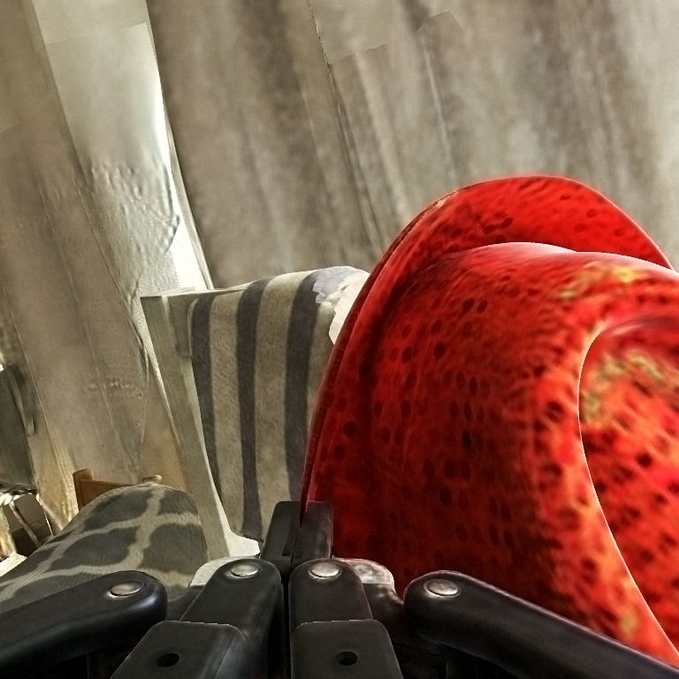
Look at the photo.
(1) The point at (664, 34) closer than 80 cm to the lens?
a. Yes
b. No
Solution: a. Yes
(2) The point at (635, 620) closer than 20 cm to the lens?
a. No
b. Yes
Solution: b. Yes
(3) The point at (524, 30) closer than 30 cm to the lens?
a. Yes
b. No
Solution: b. No
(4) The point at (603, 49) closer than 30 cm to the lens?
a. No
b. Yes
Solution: a. No
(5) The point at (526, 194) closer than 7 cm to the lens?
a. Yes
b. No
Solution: b. No
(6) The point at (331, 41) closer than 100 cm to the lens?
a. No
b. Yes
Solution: b. Yes
